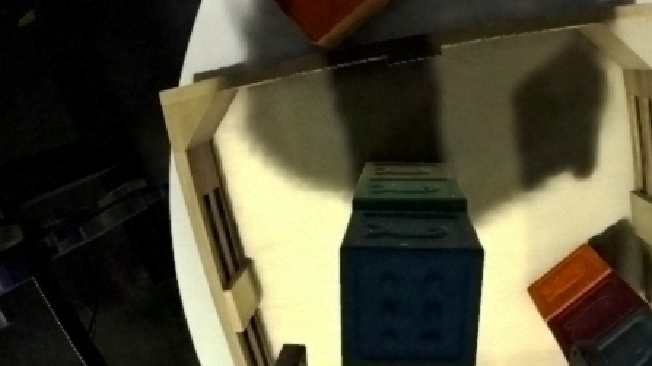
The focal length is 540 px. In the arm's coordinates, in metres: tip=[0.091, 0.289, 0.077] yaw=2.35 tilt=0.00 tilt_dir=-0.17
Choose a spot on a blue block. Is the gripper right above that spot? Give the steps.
Blue block: pixel (382, 279)
Spot straight below the gripper: (434, 317)
Offset right in the picture ≈ -0.020 m
Offset up in the picture ≈ 0.015 m
Picture right, in the arm's axes = (cos(yaw), sin(yaw)) = (cos(2.35), sin(2.35)) = (-0.703, 0.711)
Picture up, in the arm's axes = (-sin(yaw), cos(yaw)) = (-0.711, -0.703)
Move = offset right × picture right + offset up × picture up = -0.020 × (-0.703, 0.711) + 0.015 × (-0.711, -0.703) = (0.003, -0.025) m
Goal = tip + move = (0.091, 0.289) + (0.003, -0.025) = (0.094, 0.264) m
Length of the move = √(0.003² + (-0.025)²) = 0.025 m
Lined up (within 0.02 m)? 0.025 ≥ 0.02, so no
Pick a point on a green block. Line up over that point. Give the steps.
Green block: pixel (441, 196)
Spot straight below the gripper: (434, 317)
Offset right in the picture ≈ 0.007 m
Offset up in the picture ≈ 0.033 m
Picture right, in the arm's axes = (cos(yaw), sin(yaw)) = (cos(2.35), sin(2.35)) = (-0.703, 0.711)
Picture up, in the arm's axes = (-sin(yaw), cos(yaw)) = (-0.711, -0.703)
Move = offset right × picture right + offset up × picture up = 0.007 × (-0.703, 0.711) + 0.033 × (-0.711, -0.703) = (-0.028, -0.018) m
Goal = tip + move = (0.091, 0.289) + (-0.028, -0.018) = (0.063, 0.271) m
Length of the move = √((-0.028)² + (-0.018)²) = 0.033 m
Lined up before moving (within 0.02 m)? 0.033 ≥ 0.02, so no
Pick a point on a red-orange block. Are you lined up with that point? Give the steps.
Red-orange block: pixel (557, 282)
Spot straight below the gripper: (434, 317)
Offset right in the picture ≈ 0.091 m
Offset up in the picture ≈ -0.044 m, after correcting for the viewing angle (in raw pixels, the point is above the landing spot)
Picture right, in the arm's axes = (cos(yaw), sin(yaw)) = (cos(2.35), sin(2.35)) = (-0.703, 0.711)
Picture up, in the arm's axes = (-sin(yaw), cos(yaw)) = (-0.711, -0.703)
Move = offset right × picture right + offset up × picture up = 0.091 × (-0.703, 0.711) + (-0.044) × (-0.711, -0.703) = (-0.033, 0.096) m
Goal = tip + move = (0.091, 0.289) + (-0.033, 0.096) = (0.058, 0.385) m
Length of the move = √((-0.033)² + 0.096²) = 0.102 m
Lined up (within 0.02 m)? 0.102 ≥ 0.02, so no
